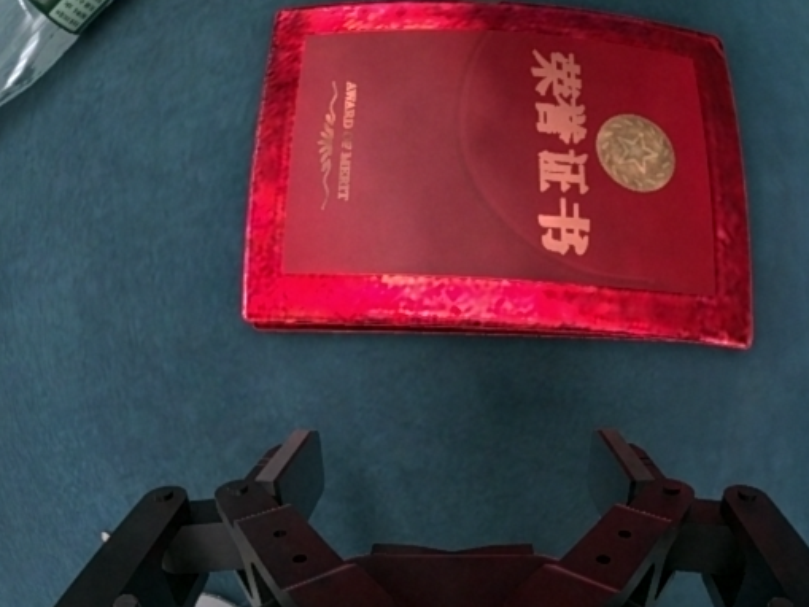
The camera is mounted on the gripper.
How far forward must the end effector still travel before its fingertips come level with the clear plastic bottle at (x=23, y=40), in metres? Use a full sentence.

Along where the gripper points, the separation between its tips and the clear plastic bottle at (x=23, y=40) is 0.043 metres.

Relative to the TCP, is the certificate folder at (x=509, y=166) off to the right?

yes

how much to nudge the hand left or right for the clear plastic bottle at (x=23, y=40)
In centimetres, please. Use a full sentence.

The left/right gap between the gripper fingers and the clear plastic bottle at (x=23, y=40) measures 23.8 centimetres to the left.

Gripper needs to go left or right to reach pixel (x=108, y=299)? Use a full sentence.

For alignment with pixel (x=108, y=299), the direction of travel is left.

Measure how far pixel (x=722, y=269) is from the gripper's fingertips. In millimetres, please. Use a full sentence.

The gap between the jaw tips and pixel (x=722, y=269) is about 136 millimetres.

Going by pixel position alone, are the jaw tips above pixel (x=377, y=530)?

Yes.

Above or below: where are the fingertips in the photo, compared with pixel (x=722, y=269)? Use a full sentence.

In the photo, the fingertips are below pixel (x=722, y=269).

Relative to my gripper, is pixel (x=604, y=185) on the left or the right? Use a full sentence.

The lateral correction needed for pixel (x=604, y=185) is to the right.

